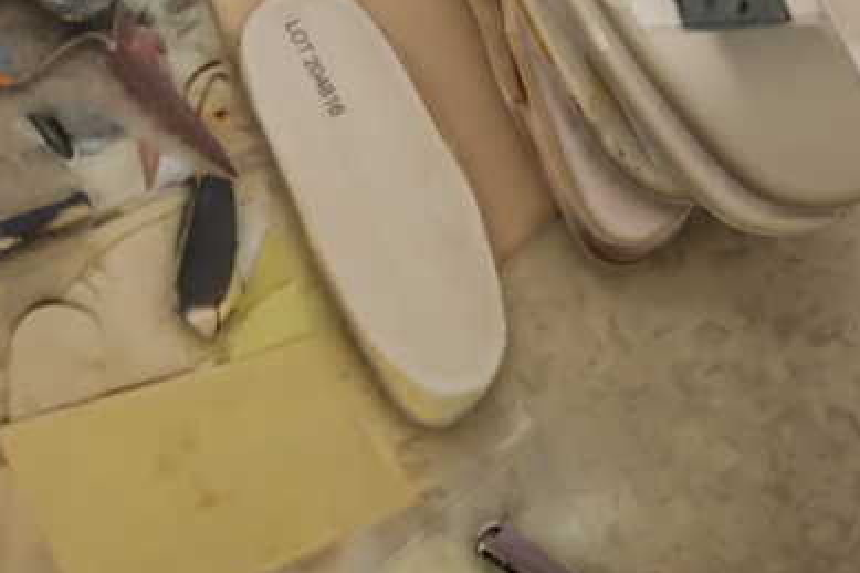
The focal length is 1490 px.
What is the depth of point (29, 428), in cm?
81.2
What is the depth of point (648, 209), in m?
0.755
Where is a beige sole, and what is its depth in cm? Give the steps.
Location: (425, 222)
Edge pixels: (305, 230), (461, 165)
Size in the image = √((461 - 305)² + (230 - 165)²) = 169 px
Real size ≈ 9.2 cm
Depth = focal length · real size / size in the image = 1490 · 9.2 / 169 = 81.1 cm
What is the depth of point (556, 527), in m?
0.822
